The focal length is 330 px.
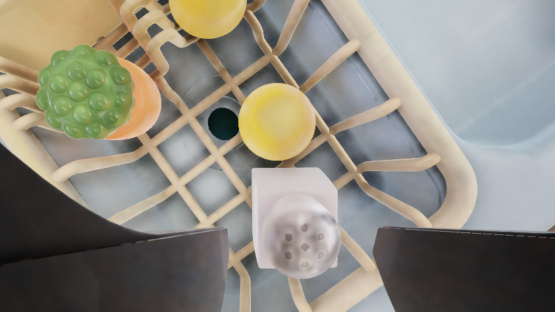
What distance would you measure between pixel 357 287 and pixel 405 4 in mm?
147

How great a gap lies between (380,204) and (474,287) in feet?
0.38

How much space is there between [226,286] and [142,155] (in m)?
0.08

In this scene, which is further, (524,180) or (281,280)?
(281,280)

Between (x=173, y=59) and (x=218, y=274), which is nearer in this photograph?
(x=218, y=274)

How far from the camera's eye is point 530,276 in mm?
49

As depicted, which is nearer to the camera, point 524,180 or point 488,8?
point 524,180

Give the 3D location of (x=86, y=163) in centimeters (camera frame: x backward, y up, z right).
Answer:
(-12.1, -0.3, -7.2)

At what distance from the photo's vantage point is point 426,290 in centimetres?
7.7

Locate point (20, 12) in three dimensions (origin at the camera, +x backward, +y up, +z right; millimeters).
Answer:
(-118, 52, -94)

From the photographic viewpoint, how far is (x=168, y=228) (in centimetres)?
17.1

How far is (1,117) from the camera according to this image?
111 millimetres

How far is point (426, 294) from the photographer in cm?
7.7

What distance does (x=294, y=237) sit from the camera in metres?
0.10

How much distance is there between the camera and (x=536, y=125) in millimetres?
142

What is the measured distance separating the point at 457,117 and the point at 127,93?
0.17m

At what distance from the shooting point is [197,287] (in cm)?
6.4
